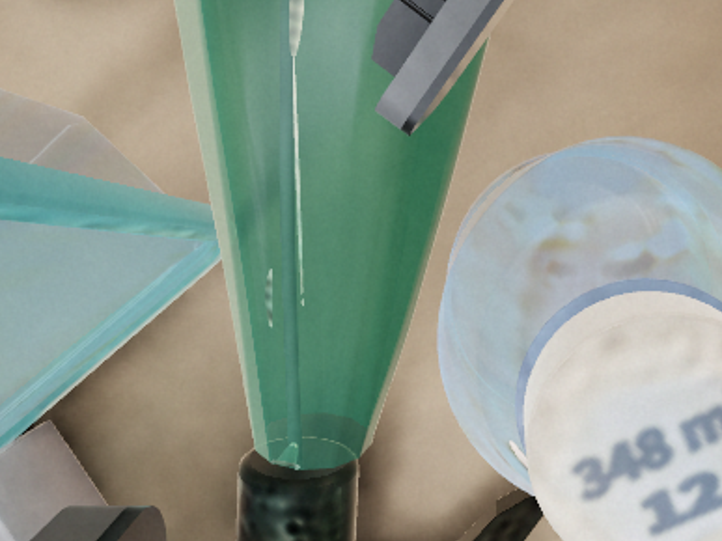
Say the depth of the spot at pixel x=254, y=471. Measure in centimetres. 20.8 cm.
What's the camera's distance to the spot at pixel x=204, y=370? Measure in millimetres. 235 mm.
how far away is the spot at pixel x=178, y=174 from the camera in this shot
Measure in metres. 0.225 m.
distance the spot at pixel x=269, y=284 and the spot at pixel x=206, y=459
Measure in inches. 3.2 in.
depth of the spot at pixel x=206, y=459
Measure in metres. 0.240 m.
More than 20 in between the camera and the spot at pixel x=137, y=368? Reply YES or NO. NO.
